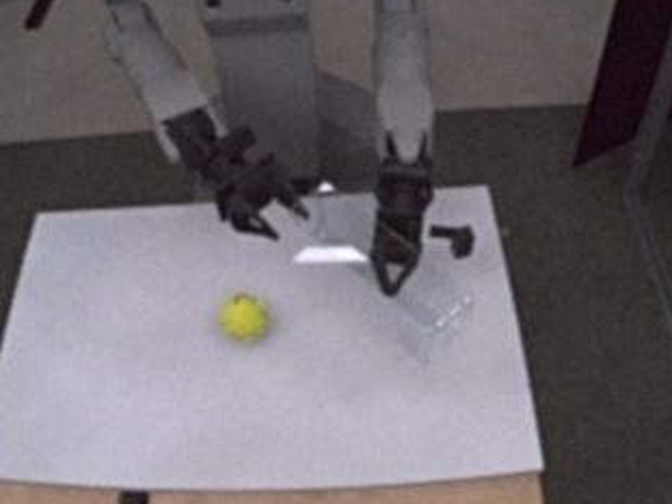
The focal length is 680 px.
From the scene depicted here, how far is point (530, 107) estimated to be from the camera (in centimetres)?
222.6

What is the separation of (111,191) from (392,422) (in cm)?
147.7

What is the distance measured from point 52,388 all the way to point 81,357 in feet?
0.211

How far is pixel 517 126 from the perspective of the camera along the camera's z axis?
217.3 centimetres

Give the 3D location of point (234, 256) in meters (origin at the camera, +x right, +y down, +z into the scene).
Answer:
(-0.162, 0.008, 1.085)

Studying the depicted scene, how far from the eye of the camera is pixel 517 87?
2292 mm

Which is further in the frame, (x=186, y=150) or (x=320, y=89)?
(x=320, y=89)

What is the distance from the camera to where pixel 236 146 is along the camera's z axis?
854mm

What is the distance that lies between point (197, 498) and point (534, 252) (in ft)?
4.248

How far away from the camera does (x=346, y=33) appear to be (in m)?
2.513

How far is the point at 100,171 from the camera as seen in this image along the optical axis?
213.9 cm

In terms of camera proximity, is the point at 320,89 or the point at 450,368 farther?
the point at 320,89

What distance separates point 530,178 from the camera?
2.040 metres

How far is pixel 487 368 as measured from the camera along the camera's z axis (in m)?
0.950

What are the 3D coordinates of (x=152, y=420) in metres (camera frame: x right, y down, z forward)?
(-0.255, 0.241, 0.922)

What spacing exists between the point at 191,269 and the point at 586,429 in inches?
41.66
